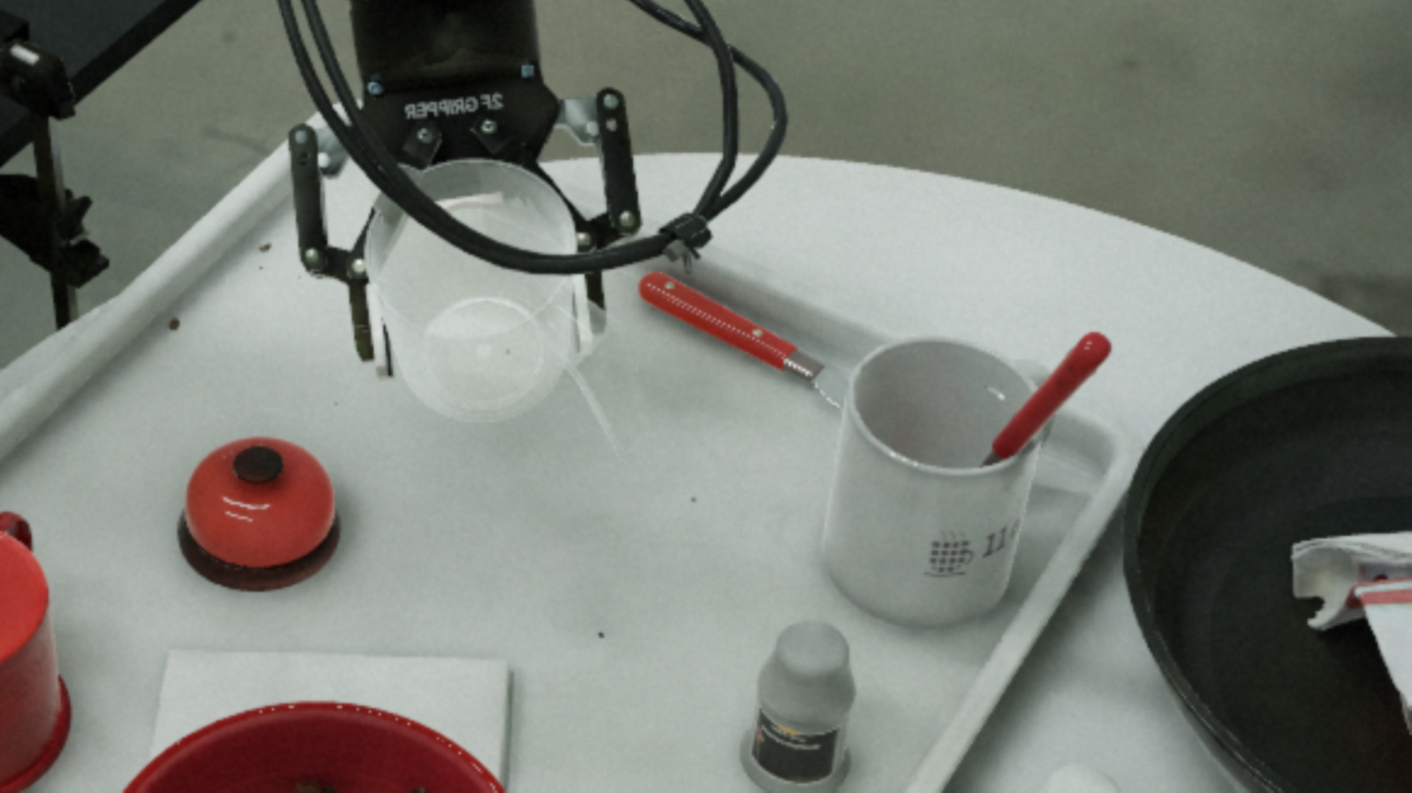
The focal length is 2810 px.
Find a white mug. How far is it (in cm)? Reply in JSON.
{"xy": [884, 554], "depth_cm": 118.4}
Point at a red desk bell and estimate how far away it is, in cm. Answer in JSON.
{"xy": [243, 542], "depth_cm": 119.5}
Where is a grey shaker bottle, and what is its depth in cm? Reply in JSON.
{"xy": [804, 728], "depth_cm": 111.0}
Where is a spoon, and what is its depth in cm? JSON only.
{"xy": [1034, 411], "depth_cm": 112.7}
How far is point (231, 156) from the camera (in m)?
2.57
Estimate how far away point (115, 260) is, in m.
2.46
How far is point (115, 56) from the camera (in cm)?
141.0
